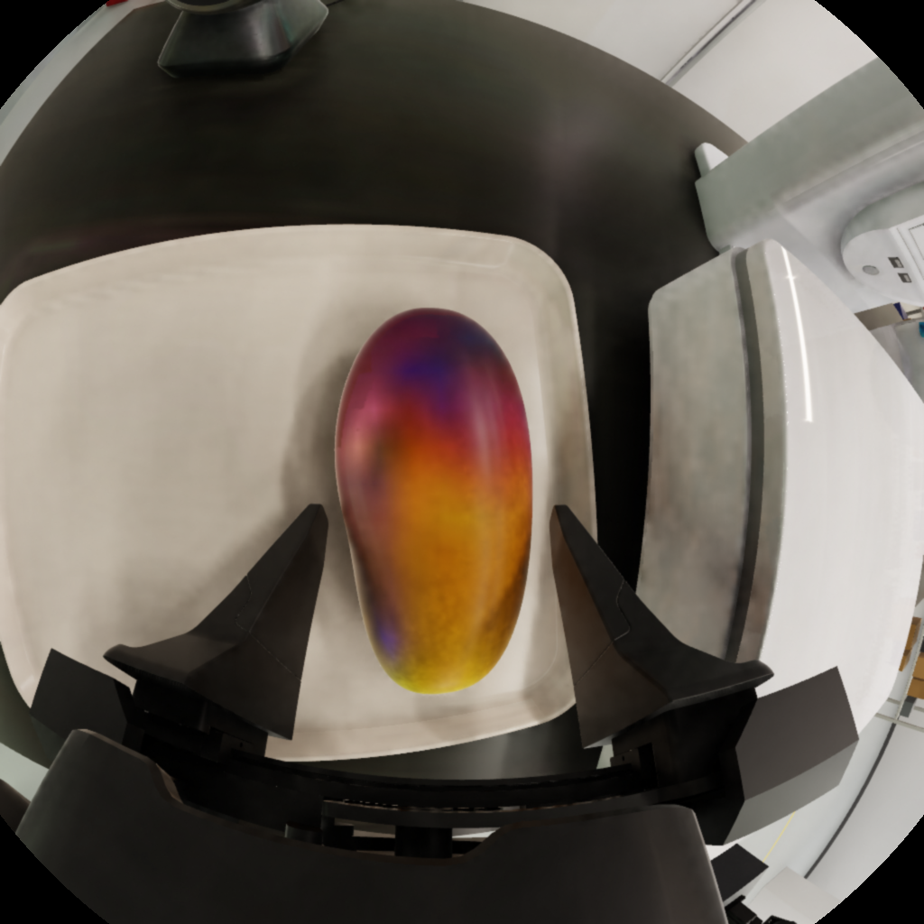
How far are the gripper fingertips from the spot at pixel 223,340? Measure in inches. about 5 in
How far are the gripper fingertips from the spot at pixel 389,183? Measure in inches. about 6 in
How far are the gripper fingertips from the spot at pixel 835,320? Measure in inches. about 8 in
